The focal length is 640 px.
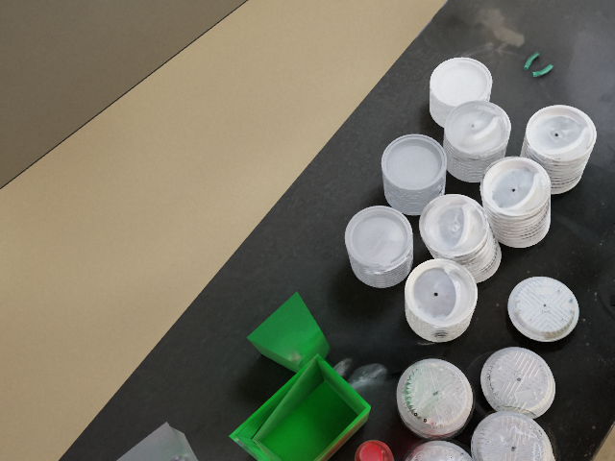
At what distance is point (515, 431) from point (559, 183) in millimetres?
682

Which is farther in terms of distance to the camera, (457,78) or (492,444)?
(457,78)

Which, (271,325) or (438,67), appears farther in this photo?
(438,67)

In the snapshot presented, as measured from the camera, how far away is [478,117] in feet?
5.64

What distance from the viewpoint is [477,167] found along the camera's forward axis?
5.621ft

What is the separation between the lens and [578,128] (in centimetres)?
165.3

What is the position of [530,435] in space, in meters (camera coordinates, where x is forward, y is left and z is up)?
(1.365, -0.476, -0.437)

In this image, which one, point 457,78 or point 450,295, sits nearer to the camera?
point 450,295

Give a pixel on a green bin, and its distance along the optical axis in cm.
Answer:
[310,419], 159.8 cm

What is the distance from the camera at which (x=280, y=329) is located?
1552mm

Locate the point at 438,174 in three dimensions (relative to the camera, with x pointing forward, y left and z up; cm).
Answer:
(165.2, -33.8, 14.5)

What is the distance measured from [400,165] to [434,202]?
0.480ft

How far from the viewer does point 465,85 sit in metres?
1.81

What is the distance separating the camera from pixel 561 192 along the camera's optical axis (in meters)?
1.74

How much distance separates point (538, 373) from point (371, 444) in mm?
470

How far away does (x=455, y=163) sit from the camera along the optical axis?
68.70 inches

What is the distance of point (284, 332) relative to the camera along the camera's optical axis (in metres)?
1.55

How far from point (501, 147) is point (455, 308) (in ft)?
1.48
